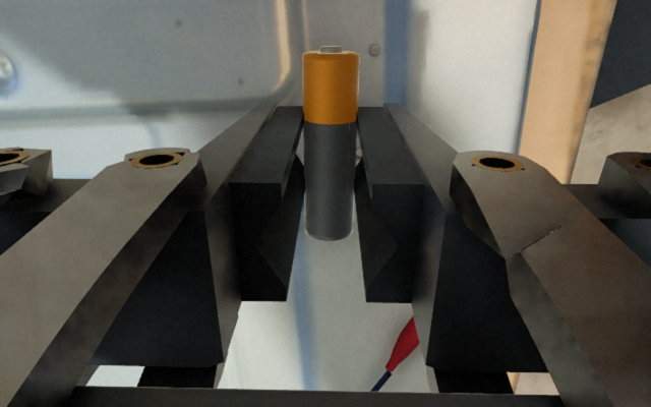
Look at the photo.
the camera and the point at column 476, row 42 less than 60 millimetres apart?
no
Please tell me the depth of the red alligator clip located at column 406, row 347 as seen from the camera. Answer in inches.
~6.6 inches
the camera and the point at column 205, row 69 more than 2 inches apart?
yes
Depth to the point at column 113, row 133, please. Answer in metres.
~0.143 metres
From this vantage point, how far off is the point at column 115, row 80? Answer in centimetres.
~13.2 centimetres
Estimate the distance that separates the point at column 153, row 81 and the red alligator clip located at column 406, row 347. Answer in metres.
~0.136 metres
